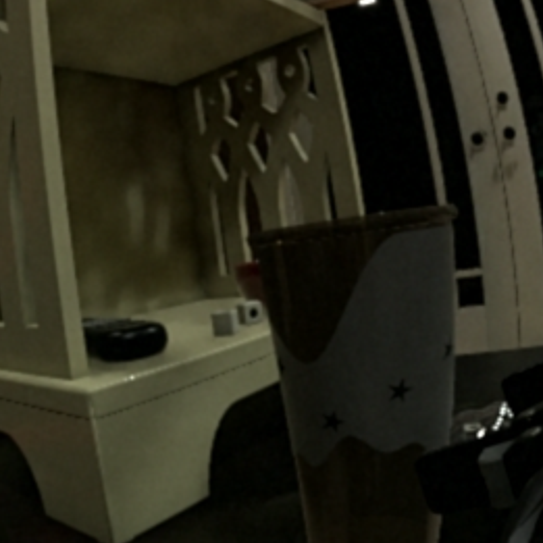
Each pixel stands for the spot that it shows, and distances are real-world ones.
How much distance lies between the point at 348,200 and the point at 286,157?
3.71 inches

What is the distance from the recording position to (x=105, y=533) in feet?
0.88

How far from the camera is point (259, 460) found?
0.39 metres

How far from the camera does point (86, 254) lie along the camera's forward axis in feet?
1.89

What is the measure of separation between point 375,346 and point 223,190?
1.701 ft

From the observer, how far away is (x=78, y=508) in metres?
0.28

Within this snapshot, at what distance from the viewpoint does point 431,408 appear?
21.1 centimetres

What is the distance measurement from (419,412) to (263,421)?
0.954 feet

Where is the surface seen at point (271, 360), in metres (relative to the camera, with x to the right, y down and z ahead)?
(0.001, 0.063, 0.392)

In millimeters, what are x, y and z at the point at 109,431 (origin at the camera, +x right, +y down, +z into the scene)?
(-81, 84, 270)

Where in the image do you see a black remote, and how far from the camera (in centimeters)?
(119,338), 31.4 centimeters

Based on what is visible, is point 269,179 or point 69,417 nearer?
point 69,417

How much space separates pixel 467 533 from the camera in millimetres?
248

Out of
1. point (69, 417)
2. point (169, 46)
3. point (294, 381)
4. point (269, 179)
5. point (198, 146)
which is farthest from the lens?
point (198, 146)

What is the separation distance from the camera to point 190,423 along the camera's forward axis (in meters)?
0.32

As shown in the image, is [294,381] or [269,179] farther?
[269,179]

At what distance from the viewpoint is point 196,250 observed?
0.72 m

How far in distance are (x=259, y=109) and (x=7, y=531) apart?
0.53 meters

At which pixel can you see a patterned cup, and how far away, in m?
(348,315), 0.201 m
